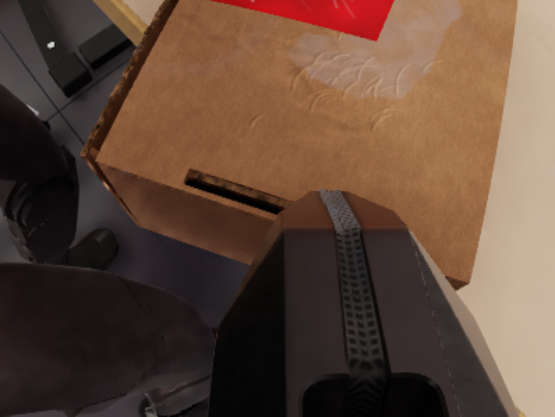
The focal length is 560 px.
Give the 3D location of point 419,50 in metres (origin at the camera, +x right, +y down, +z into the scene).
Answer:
(0.038, -0.043, 0.143)

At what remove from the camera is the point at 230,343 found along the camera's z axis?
6.5 cm

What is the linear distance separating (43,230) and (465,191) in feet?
2.16

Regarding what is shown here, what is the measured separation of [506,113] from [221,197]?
13.1 centimetres

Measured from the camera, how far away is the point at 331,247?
7.2 centimetres

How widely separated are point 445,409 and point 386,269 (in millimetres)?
21

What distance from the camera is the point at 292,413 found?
0.05m

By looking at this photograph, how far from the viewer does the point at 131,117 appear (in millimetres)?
135

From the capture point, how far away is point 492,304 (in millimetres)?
178

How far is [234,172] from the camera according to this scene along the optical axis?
0.13 metres

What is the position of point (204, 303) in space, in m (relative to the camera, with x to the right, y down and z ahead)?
(-0.129, 0.166, 0.959)

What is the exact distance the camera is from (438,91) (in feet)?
0.46

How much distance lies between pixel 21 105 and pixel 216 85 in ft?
1.48

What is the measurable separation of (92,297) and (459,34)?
284 millimetres

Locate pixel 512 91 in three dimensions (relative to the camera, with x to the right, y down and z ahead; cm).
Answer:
(9.4, -4.7, 20.6)

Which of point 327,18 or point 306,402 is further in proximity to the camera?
point 327,18

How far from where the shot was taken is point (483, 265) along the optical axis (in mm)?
182

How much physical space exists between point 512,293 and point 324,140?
0.313 ft

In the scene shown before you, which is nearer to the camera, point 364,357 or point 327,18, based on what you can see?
point 364,357

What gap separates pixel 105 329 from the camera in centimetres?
33.3
